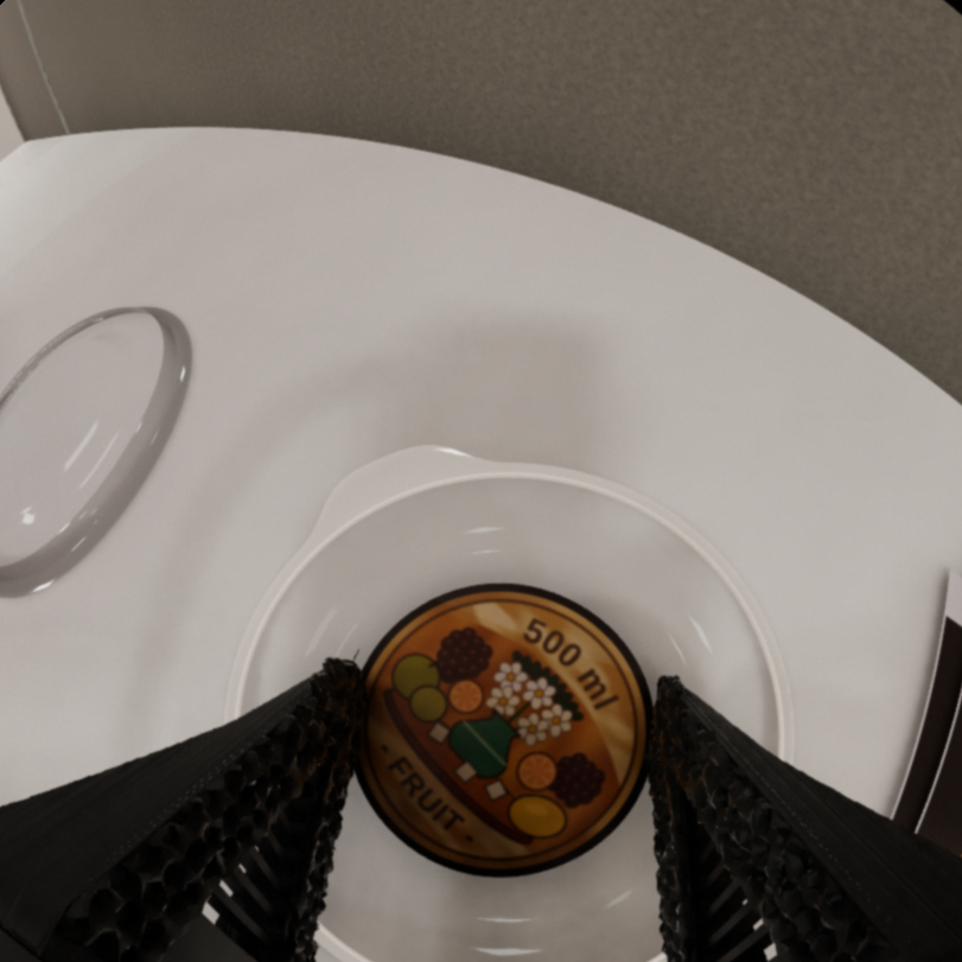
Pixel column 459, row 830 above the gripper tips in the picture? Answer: No.
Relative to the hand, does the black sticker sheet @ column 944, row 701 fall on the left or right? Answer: Right, no doubt.
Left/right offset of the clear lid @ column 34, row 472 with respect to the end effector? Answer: From here, 190 mm left.
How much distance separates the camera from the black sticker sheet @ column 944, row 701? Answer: It's roughly 111 mm from the lens.
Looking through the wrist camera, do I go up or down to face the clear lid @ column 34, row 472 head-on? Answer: Up, toward the clear lid @ column 34, row 472.
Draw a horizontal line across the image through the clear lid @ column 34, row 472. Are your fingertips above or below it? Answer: In the image, the fingertips are below the clear lid @ column 34, row 472.
